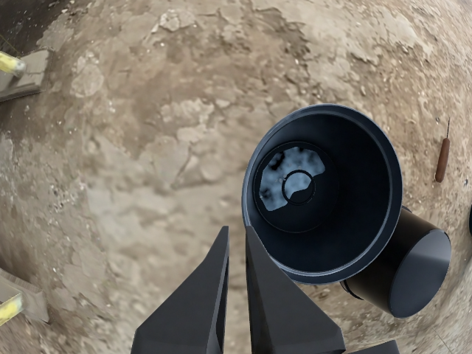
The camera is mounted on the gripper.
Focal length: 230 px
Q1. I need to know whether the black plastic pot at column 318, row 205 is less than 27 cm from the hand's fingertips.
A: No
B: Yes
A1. B: Yes

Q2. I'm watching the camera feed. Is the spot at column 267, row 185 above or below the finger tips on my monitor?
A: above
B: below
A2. A: above

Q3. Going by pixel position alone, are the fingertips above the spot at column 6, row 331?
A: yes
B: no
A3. A: yes

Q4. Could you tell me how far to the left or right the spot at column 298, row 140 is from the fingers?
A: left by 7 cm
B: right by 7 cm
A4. B: right by 7 cm

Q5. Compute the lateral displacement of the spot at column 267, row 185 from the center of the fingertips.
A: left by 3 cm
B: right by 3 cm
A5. B: right by 3 cm

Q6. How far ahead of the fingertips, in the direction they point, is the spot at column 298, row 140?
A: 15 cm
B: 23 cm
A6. A: 15 cm

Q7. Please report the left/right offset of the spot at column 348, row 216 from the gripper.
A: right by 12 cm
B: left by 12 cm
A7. A: right by 12 cm

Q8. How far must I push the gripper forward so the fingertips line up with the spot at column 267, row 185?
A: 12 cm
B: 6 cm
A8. A: 12 cm

